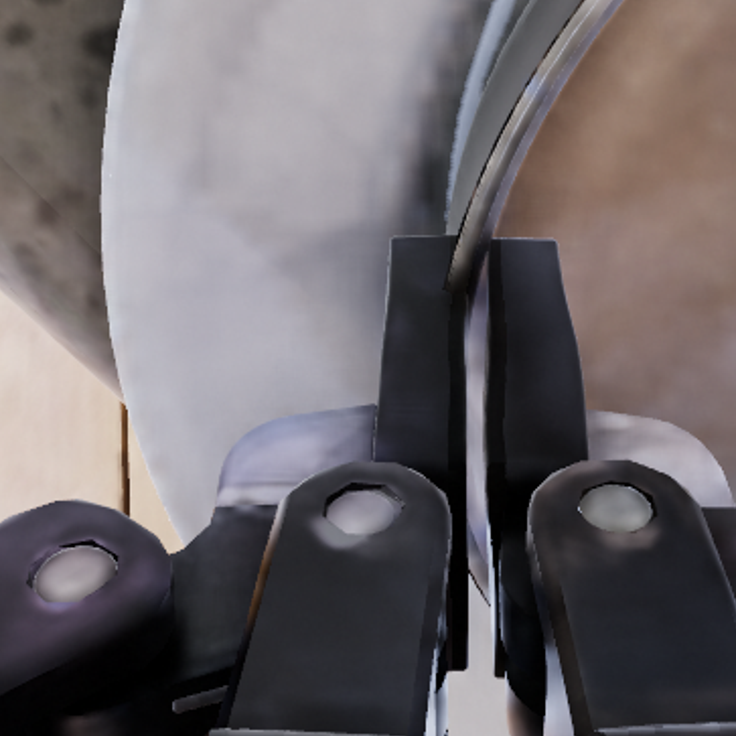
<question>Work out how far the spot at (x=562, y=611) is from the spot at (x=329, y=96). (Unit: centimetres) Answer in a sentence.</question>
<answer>The Euclidean distance from the spot at (x=562, y=611) to the spot at (x=329, y=96) measures 6.0 centimetres.</answer>
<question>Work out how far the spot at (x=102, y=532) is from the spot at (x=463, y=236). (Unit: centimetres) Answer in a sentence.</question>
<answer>The Euclidean distance from the spot at (x=102, y=532) to the spot at (x=463, y=236) measures 4.2 centimetres.</answer>
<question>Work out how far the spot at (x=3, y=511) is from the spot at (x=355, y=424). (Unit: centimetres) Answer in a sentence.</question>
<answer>The Euclidean distance from the spot at (x=3, y=511) to the spot at (x=355, y=424) measures 55.9 centimetres.</answer>
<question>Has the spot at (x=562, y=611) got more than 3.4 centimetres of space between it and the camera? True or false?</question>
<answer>True.</answer>
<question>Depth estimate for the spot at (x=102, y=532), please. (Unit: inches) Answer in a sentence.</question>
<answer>The spot at (x=102, y=532) sits 3.5 inches from the camera.</answer>
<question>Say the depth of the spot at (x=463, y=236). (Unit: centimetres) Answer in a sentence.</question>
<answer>From where the picture was taken, the spot at (x=463, y=236) is about 11.4 centimetres away.</answer>
